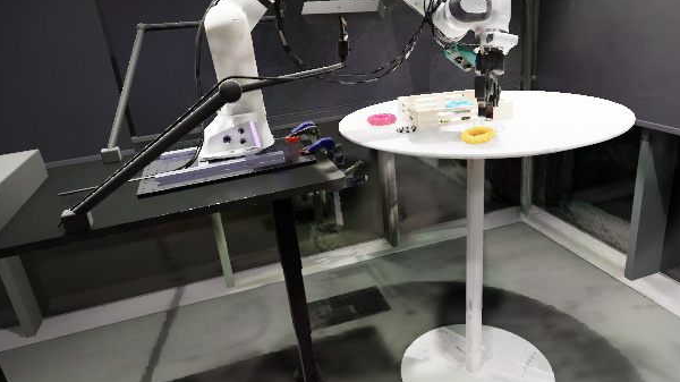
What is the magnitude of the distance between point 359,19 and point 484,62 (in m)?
0.424

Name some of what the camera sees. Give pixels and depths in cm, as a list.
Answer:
- orange donut toy [483,132]: 128.0 cm
- wooden tray box [432,116]: 145.8 cm

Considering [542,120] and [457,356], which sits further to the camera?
[457,356]

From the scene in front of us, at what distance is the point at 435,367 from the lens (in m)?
1.988

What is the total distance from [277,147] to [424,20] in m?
0.562

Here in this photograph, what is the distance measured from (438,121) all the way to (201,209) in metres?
0.748

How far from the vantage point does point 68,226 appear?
1058 millimetres

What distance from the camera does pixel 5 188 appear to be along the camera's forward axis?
119.0 centimetres

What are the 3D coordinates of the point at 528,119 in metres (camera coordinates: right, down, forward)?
(0.574, -0.217, 1.458)

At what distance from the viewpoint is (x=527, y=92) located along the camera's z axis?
1877 millimetres

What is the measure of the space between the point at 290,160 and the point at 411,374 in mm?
1124

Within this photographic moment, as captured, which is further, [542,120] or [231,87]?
[542,120]

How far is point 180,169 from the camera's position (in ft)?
4.368

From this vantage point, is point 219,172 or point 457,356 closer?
point 219,172

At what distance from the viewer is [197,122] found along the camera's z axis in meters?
0.848

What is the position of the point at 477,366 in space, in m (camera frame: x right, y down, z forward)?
(0.549, 0.699, 1.924)

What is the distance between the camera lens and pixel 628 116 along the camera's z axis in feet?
4.553

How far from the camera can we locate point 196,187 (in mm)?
1247
